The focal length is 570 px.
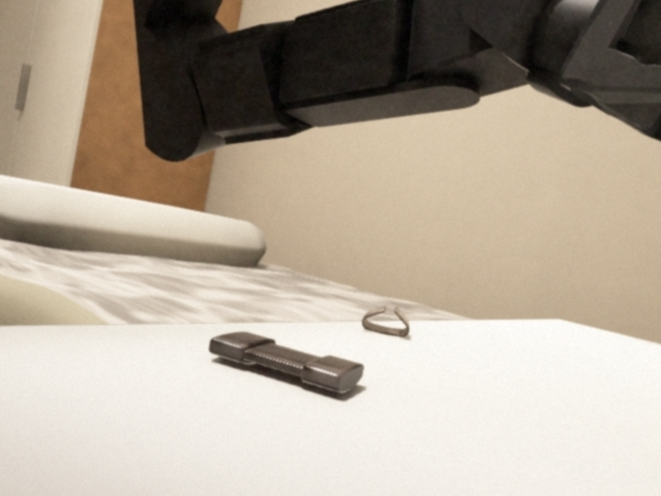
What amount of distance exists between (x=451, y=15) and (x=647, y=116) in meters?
0.140

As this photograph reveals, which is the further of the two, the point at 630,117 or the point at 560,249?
the point at 560,249

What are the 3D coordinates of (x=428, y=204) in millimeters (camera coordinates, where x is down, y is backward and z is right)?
(-116, -1508, 260)

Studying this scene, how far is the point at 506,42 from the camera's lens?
0.999ft

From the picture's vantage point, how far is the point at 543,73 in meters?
0.308

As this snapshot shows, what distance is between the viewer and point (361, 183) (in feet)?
5.427

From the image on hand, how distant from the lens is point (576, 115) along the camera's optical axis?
1.286 m

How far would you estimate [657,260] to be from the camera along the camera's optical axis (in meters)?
1.154

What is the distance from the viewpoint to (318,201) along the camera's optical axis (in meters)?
1.752

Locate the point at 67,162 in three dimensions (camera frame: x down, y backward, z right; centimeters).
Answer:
(-25.0, -168.3, -76.5)

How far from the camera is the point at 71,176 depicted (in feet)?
5.569

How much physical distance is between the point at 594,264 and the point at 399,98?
3.299ft

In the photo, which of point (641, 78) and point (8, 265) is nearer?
point (641, 78)

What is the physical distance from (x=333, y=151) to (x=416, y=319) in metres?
0.825

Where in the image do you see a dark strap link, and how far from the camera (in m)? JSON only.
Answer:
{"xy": [277, 358], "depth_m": 0.074}

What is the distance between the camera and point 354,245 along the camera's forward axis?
164.8cm

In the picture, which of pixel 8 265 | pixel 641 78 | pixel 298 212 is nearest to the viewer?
pixel 641 78

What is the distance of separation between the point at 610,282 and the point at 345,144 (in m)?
0.843
